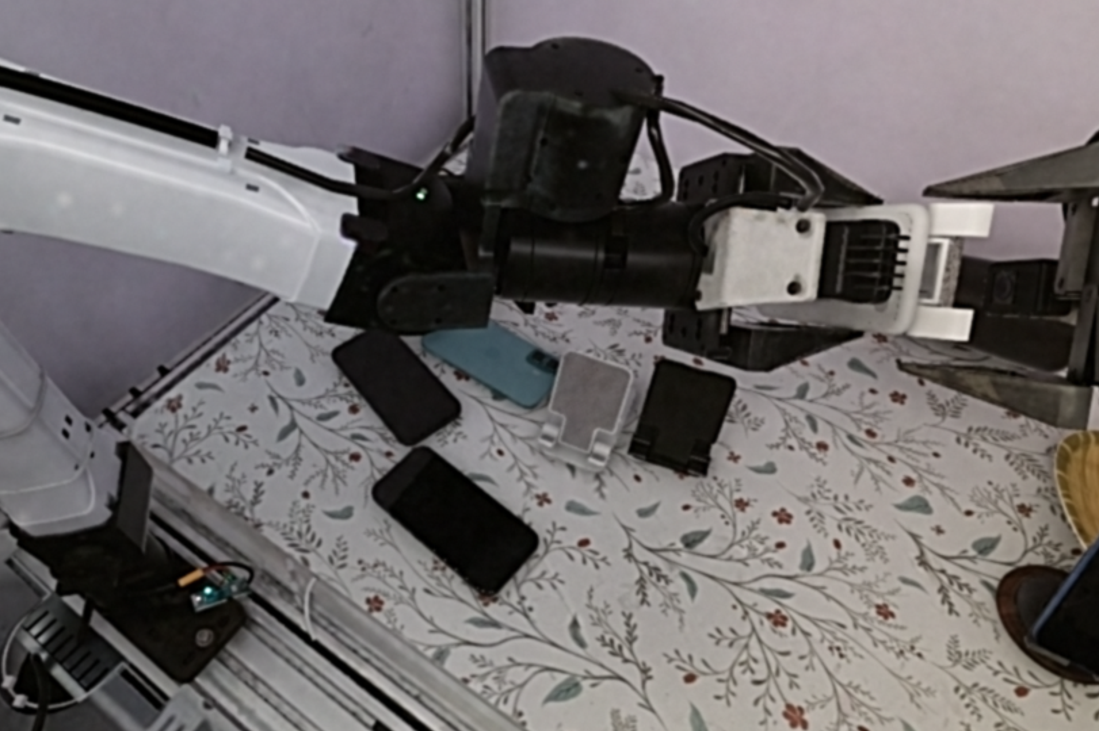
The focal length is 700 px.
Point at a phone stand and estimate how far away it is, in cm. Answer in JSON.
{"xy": [1023, 588], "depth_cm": 57.6}
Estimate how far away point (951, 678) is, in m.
0.540
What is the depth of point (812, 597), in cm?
58.0
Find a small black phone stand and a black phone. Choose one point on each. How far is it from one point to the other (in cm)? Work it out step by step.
Small black phone stand: pixel (682, 440), depth ≈ 63.4 cm
Black phone: pixel (480, 523), depth ≈ 61.1 cm
Gap in the image plane ≈ 19.5 cm
Depth gap = 63.4 - 61.1 = 2.3 cm
Distance = sqrt(gap in the image plane^2 + depth gap^2) = sqrt(19.5^2 + 2.3^2) = 19.6 cm
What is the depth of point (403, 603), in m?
0.578
